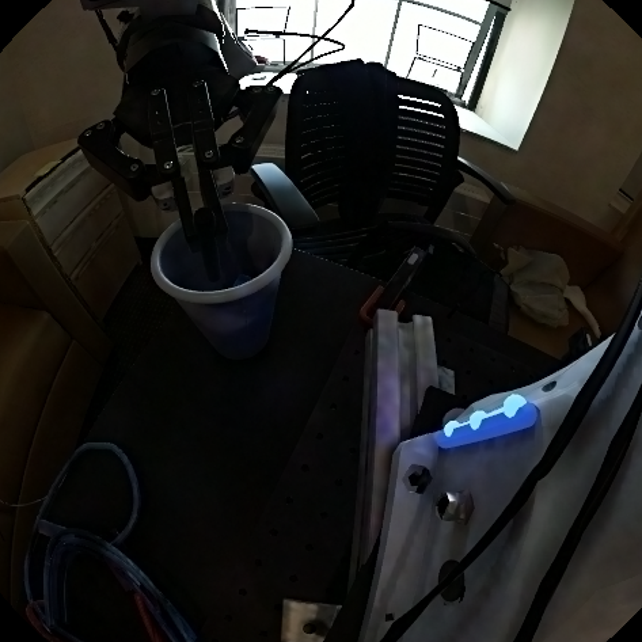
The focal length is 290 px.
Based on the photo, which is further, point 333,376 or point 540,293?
point 540,293

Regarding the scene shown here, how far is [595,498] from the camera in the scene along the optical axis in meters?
0.042

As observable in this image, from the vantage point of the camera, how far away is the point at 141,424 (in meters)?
0.196

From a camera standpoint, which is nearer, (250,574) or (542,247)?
(250,574)

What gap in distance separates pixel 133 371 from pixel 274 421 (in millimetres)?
135

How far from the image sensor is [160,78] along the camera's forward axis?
0.120 meters

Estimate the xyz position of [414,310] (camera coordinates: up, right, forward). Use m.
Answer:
(0.011, 0.096, 0.288)

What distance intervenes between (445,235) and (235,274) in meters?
0.617

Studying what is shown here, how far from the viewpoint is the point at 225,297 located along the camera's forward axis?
0.471 ft

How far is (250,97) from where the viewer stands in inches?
5.39

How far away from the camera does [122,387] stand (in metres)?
0.210

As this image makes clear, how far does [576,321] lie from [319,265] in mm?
920

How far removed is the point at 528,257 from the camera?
66.7cm

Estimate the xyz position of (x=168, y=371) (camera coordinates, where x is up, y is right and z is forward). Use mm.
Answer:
(-43, -131, 225)

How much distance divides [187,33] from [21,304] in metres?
0.958

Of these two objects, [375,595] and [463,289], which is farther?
[463,289]

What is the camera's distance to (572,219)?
62.9cm
